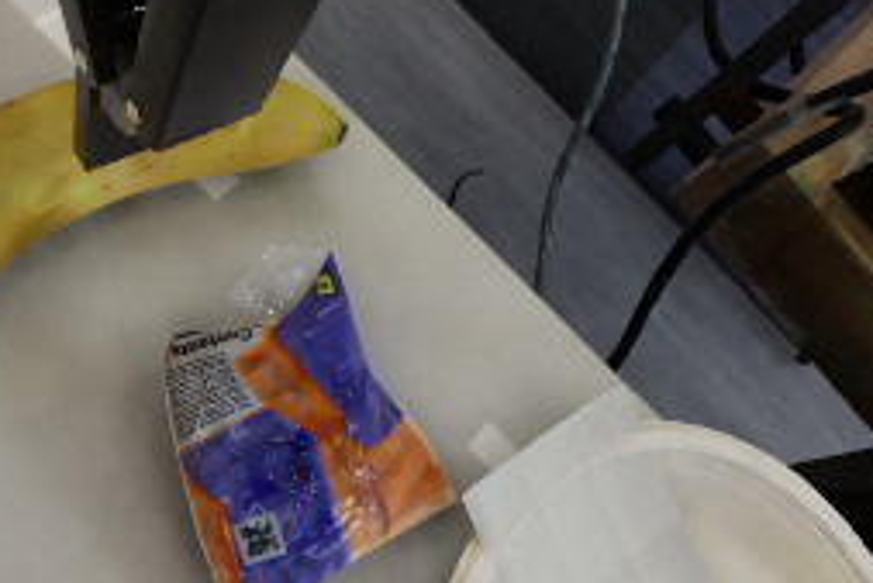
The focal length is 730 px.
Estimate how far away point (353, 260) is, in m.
0.285
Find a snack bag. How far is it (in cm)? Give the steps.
Position in the image: (326, 498)
Opposite edges: (226, 328), (348, 562)
Span in the image = sqrt((348 - 226)**2 + (562 - 328)**2) = 264 px
True span ~ 8.0 cm
Distance from the camera = focal length * true span / span in the image = 730 * 8.0 / 264 = 22.1 cm
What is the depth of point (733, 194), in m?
0.384
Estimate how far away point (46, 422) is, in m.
0.232
